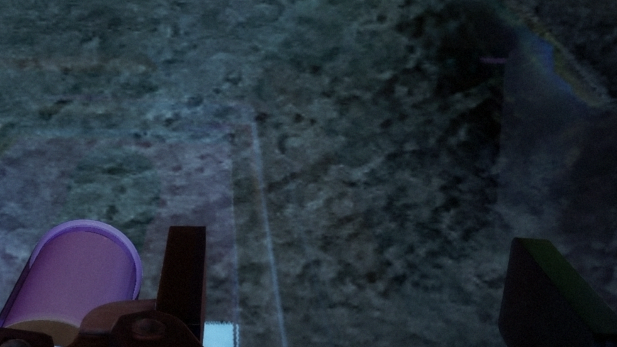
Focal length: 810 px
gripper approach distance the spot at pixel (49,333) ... 0.05 m
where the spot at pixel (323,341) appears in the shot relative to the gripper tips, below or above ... Below
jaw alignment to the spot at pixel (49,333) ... Left: 0.07 m; down: 0.04 m
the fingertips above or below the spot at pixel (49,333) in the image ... Above
